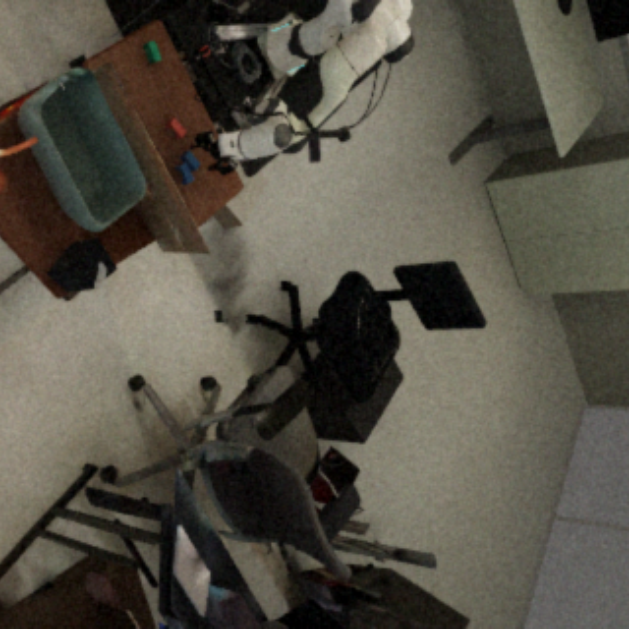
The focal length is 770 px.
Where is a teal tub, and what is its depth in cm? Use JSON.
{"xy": [59, 132], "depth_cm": 225.7}
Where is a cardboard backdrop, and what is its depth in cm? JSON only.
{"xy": [173, 223], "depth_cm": 231.7}
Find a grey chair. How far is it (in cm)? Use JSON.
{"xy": [262, 490], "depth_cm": 246.9}
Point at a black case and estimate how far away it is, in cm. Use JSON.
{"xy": [93, 258], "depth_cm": 216.1}
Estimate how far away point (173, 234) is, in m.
2.367
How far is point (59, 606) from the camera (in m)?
2.654
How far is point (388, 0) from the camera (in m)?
2.098
